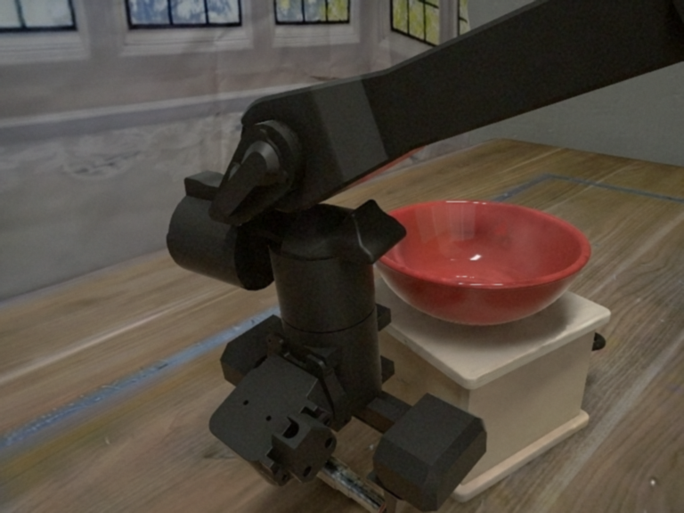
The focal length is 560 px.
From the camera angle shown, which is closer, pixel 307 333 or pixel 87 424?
pixel 307 333

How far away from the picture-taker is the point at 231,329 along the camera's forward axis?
62.3 cm

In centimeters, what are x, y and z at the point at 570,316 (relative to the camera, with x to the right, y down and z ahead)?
(17.1, 4.5, 41.9)

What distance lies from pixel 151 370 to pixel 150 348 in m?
0.04

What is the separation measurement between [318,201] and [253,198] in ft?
0.12

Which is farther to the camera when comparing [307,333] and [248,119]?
[307,333]

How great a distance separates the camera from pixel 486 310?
365 millimetres

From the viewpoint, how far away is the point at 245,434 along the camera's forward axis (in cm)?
30.4

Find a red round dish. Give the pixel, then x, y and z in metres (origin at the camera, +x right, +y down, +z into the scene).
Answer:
(446, 254), at (0.091, -0.002, 0.489)

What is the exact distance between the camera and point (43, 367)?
1.864 feet

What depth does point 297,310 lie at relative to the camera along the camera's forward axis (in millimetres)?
306

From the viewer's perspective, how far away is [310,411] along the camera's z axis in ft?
1.00

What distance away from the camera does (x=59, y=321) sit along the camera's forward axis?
0.65 m

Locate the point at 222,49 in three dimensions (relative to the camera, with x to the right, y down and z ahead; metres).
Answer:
(-0.169, -0.292, 0.790)

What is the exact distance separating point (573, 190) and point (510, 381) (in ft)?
2.40

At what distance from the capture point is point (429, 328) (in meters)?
0.41

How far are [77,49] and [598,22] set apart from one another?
635 millimetres

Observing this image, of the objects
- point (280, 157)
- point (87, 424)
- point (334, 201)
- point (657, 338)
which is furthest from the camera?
point (334, 201)
